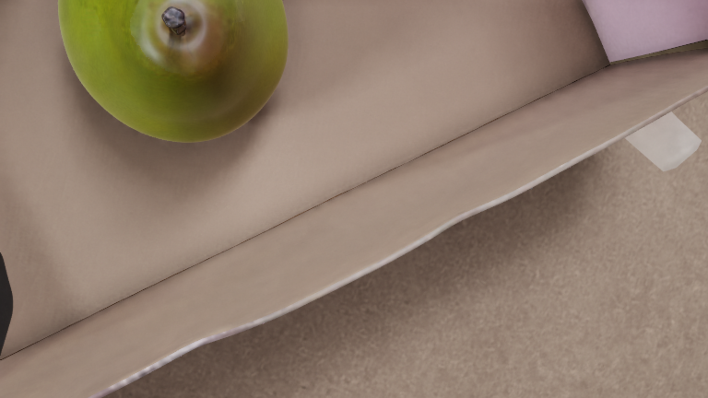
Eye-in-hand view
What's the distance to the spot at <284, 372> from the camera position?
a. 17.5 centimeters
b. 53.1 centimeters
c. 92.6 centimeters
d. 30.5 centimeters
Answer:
d. 30.5 centimeters
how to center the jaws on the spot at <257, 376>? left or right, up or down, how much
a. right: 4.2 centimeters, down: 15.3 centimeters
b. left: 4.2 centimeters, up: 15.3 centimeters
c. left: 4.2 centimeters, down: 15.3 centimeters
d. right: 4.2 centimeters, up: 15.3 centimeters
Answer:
c. left: 4.2 centimeters, down: 15.3 centimeters
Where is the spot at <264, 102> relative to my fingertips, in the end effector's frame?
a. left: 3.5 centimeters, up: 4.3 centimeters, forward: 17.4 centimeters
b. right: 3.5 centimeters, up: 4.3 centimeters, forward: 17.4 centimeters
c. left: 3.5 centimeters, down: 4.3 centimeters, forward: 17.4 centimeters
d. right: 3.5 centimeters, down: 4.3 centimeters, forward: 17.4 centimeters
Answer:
c. left: 3.5 centimeters, down: 4.3 centimeters, forward: 17.4 centimeters
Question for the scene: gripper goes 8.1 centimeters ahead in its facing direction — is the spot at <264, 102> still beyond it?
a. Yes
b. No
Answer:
a. Yes
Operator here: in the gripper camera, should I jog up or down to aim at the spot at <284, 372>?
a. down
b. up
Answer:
a. down
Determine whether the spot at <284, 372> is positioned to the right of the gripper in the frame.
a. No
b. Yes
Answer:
a. No
